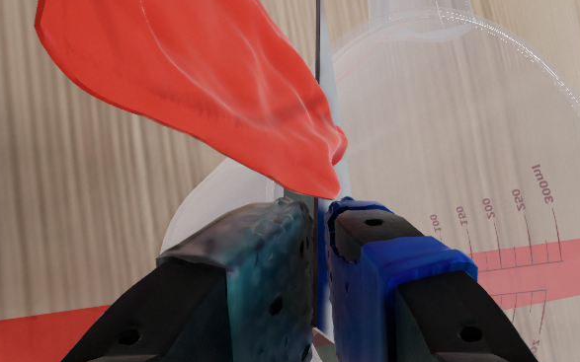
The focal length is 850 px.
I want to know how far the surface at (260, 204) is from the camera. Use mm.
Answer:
105 millimeters from the camera.
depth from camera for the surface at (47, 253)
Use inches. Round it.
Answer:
It's about 8 inches away.
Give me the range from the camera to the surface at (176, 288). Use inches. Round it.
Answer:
3 inches.
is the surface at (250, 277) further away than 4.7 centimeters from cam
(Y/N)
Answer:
Y
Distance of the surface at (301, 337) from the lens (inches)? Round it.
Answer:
That's 4 inches.
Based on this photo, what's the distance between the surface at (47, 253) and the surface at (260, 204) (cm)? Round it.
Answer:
roughly 12 centimeters
